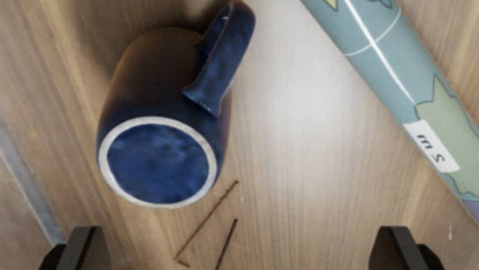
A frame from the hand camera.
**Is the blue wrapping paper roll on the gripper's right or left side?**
With respect to the fingers, the blue wrapping paper roll is located on the right.

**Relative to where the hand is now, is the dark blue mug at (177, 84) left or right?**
Relative to the gripper, the dark blue mug at (177, 84) is on the left.

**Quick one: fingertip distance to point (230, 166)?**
The distance separating point (230, 166) from the fingertips is 0.220 m.

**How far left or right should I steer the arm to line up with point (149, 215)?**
With respect to the gripper tips, the lateral displacement of point (149, 215) is 0.082 m to the left.

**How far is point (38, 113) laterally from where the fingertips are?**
With respect to the gripper tips, the lateral displacement of point (38, 113) is 0.154 m to the left.

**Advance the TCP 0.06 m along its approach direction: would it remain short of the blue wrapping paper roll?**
Yes

